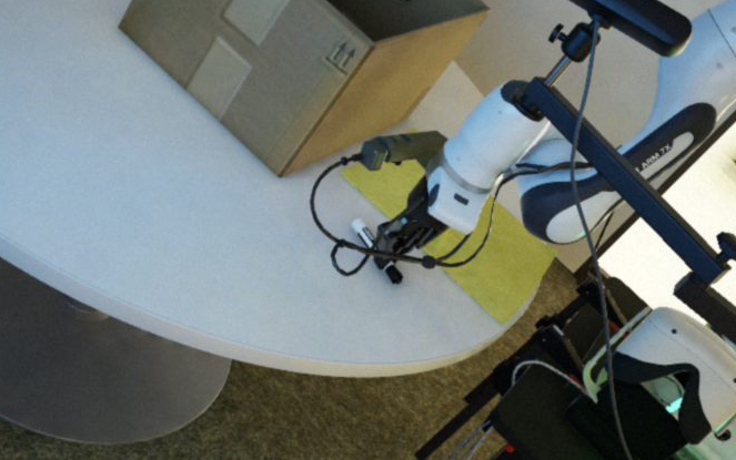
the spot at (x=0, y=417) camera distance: 165 cm
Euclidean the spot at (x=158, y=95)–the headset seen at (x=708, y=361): 85 cm
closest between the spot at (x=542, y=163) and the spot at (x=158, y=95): the spot at (x=542, y=163)
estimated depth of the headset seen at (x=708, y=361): 116 cm
